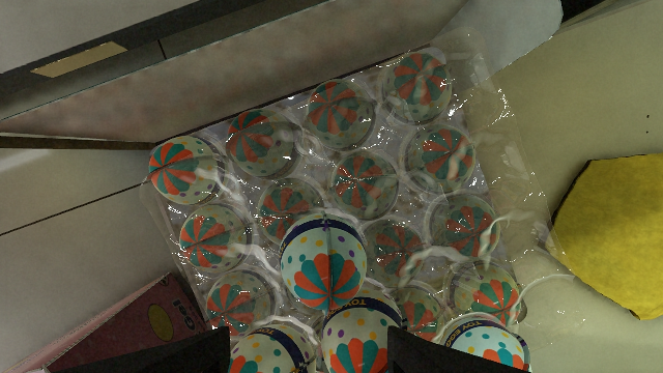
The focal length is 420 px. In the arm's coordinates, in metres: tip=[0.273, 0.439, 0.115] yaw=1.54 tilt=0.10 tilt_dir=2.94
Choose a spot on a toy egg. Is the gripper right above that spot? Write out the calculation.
Toy egg: at (338, 274)
Where the gripper would land: (312, 299)
Error right in the image ~ 0.013 m
Error up in the image ~ 0.013 m
Image right, in the arm's axes = (cos(yaw), sin(yaw)) = (cos(1.54), sin(1.54)) = (0.031, 1.000)
Image up, in the arm's axes = (-sin(yaw), cos(yaw)) = (-1.000, 0.031)
Move = error right * image right + error up * image up = 0.013 * (0.031, 1.000) + 0.013 * (-1.000, 0.031) = (-0.013, 0.013) m
Target = tip + move = (0.273, 0.439) + (-0.013, 0.013) = (0.260, 0.452) m
Length of the move = sqrt((-0.013)**2 + 0.013**2) = 0.018 m
Lined up (within 0.02 m)? 0.018 < 0.02, so yes
